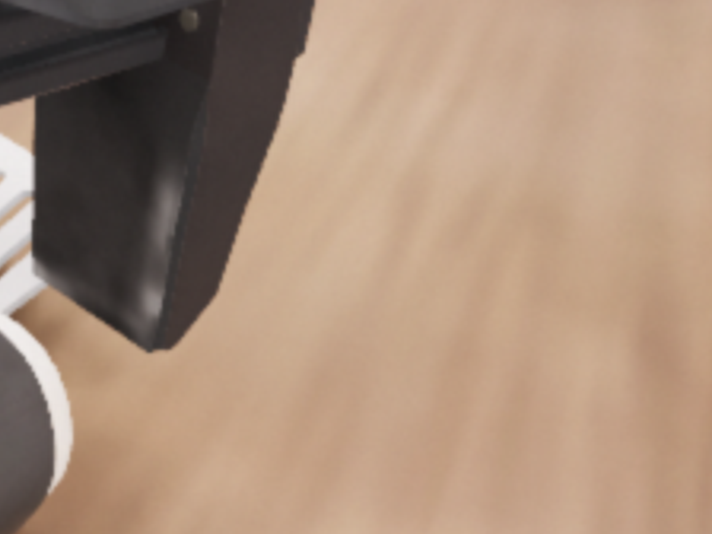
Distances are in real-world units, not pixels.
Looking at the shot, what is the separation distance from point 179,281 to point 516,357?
84 mm

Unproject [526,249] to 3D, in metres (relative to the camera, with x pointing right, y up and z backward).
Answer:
(0.029, 0.003, -0.297)

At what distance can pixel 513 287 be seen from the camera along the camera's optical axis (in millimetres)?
286

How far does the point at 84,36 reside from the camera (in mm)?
179

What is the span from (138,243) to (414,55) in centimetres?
17.1

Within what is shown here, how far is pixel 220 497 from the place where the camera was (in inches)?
8.87

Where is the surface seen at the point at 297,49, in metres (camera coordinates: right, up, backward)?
(-0.007, 0.024, -0.192)

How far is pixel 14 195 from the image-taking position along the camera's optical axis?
0.247 metres

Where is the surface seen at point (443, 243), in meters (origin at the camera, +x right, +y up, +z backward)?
(0.015, 0.004, -0.294)

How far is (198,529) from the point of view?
21.9 centimetres

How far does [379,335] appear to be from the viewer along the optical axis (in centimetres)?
26.6

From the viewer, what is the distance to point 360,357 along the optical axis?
0.851 ft

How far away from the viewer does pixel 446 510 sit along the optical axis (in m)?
0.233

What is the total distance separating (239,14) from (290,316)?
0.297ft

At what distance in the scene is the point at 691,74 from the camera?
376mm
